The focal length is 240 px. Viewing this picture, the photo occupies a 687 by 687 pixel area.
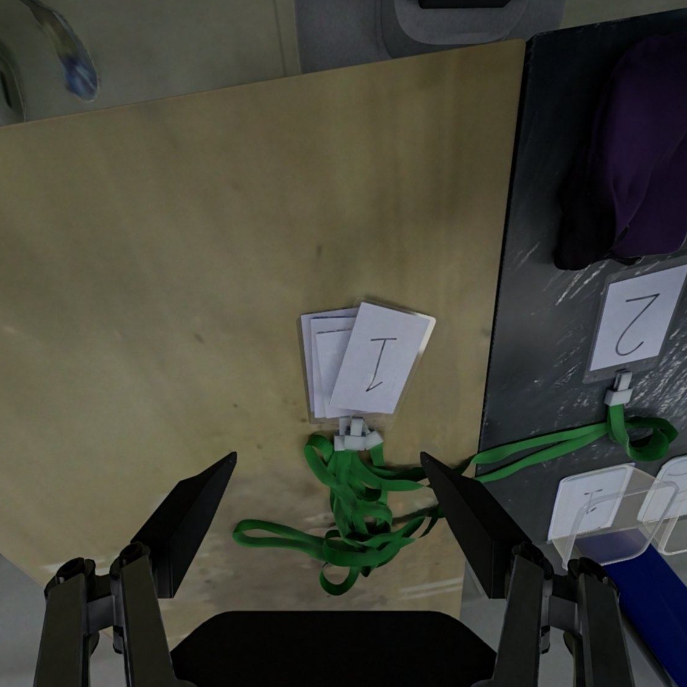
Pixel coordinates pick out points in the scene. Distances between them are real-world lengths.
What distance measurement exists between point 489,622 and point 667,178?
1118 mm

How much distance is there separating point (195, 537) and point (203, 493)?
0.55 inches

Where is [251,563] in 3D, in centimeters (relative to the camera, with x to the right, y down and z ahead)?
(-13.7, 31.2, 36.0)

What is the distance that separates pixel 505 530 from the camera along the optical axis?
88 mm

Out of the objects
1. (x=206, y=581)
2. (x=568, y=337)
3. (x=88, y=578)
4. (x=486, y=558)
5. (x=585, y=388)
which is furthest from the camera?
(x=206, y=581)

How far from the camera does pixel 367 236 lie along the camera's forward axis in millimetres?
180

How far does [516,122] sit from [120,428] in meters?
0.421

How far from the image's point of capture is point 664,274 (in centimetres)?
22.9

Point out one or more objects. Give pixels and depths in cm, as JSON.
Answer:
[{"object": "clear plastic tray", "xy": [628, 511], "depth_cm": 39.1}, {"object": "white badge", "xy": [392, 334], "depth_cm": 20.9}]

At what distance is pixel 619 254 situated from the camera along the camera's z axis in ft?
0.576

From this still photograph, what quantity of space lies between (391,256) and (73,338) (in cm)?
27.1

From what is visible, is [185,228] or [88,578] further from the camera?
[185,228]

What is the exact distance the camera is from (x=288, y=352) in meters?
0.215

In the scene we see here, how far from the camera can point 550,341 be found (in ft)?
0.817

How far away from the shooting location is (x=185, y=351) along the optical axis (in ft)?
0.660

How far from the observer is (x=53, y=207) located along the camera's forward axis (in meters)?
0.141

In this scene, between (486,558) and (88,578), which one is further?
(486,558)

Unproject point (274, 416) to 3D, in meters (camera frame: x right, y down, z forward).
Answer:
(-0.074, 0.072, 0.246)
